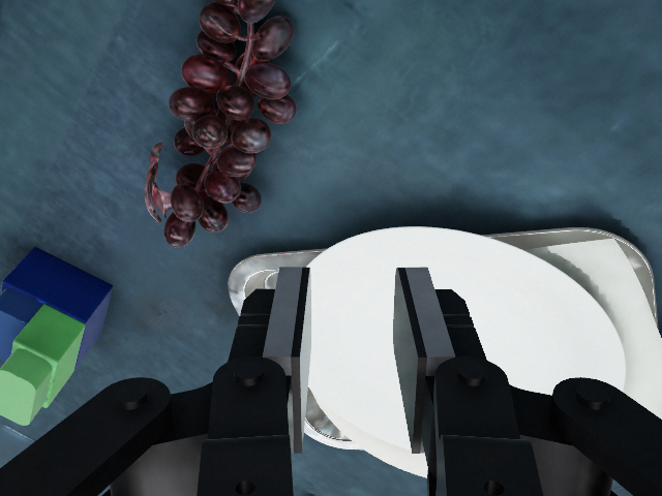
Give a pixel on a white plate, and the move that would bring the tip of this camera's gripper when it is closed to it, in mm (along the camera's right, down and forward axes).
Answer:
[380,447], offset (30, 128, 363)

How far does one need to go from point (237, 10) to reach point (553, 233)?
196mm

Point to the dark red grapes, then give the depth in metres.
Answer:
[202, 71], 0.360 metres

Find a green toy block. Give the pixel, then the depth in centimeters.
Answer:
(53,351), 48.4 centimeters

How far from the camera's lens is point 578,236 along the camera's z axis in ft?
1.24

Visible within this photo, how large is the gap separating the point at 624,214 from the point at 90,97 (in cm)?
30.8

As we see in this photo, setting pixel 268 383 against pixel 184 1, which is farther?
pixel 184 1

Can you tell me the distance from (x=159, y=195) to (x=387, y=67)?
0.484 feet

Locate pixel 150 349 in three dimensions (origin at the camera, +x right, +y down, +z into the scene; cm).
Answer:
(-14.2, 8.0, 57.3)

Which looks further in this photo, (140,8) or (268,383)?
(140,8)

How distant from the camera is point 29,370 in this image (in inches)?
18.56

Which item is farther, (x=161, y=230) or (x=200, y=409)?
(x=161, y=230)

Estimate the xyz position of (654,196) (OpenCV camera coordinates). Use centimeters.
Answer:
(16.3, -2.6, 36.6)

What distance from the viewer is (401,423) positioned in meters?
0.51

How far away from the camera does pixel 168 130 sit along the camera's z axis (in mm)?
429

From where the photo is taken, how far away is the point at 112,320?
56.3 centimetres

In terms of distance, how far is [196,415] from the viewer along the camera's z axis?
0.392 feet

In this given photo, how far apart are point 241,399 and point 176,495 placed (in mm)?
20

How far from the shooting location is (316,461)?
1.986ft

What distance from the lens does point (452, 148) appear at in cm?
38.2
